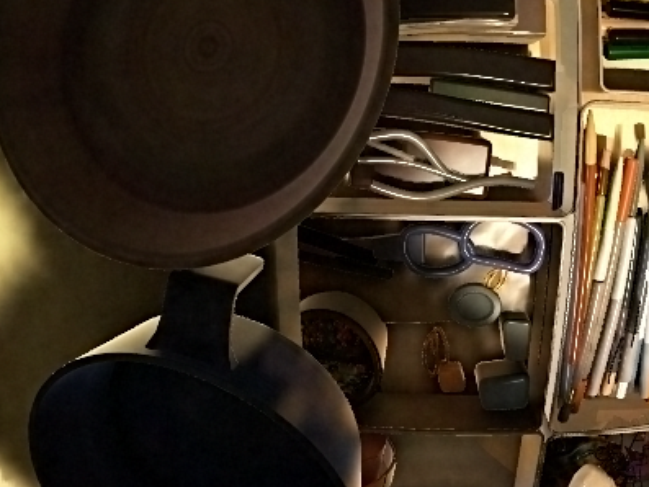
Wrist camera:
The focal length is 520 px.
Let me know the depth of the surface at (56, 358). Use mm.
192

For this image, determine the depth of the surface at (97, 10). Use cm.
14.7

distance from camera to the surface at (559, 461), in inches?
14.6

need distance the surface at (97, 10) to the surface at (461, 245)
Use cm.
25.8

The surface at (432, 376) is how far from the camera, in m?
0.373

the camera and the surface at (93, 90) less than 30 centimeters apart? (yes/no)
Yes

